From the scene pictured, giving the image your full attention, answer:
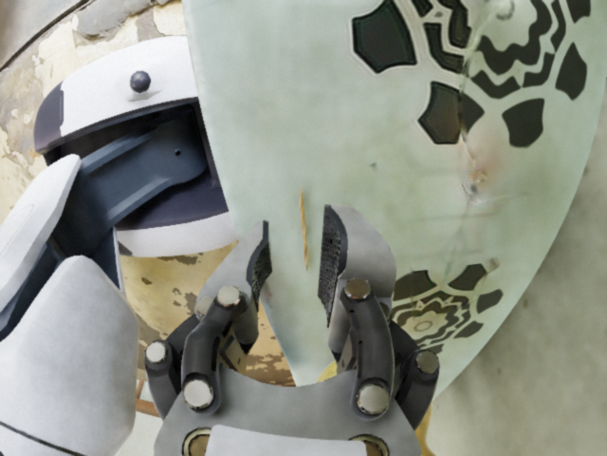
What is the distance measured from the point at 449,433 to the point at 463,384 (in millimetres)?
118

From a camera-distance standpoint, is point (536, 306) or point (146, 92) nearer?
point (536, 306)

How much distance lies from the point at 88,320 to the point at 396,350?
10.27 inches

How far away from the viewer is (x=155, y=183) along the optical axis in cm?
64.2

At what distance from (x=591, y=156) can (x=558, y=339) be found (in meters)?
0.157

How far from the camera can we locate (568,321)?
5.62 inches

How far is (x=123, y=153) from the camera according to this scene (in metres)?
0.532

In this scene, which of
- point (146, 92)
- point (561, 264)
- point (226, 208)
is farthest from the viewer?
point (226, 208)

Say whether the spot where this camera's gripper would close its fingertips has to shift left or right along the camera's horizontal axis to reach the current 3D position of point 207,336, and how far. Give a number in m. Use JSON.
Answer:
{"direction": "left", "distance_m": 0.022}

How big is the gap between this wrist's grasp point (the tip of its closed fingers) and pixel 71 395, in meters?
0.229

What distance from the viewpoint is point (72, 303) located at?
0.179m

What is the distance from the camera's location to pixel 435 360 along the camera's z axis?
7.3cm

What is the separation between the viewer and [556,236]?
16.6 centimetres

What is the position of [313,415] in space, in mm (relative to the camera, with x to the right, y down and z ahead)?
(3, 47, 58)

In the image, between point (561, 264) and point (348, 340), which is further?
point (561, 264)

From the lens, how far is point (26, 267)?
164mm

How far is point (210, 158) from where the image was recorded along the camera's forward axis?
2.250 ft

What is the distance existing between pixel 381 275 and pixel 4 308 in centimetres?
31.3

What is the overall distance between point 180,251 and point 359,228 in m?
0.759

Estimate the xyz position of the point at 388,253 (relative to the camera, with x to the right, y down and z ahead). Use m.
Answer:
(0.027, 0.008, 0.085)

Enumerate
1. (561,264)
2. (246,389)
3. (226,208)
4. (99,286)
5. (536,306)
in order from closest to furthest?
(246,389), (561,264), (536,306), (99,286), (226,208)

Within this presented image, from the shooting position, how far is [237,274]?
0.099 metres

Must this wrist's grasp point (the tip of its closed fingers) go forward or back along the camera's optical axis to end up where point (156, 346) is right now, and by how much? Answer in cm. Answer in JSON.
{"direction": "back", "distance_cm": 5.8}

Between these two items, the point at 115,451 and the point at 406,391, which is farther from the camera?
the point at 115,451

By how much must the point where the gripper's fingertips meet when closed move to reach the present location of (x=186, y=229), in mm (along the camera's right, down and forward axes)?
(-303, 5, 537)

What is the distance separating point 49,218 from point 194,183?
0.561 metres

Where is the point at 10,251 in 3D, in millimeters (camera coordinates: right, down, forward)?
(-284, 23, 154)
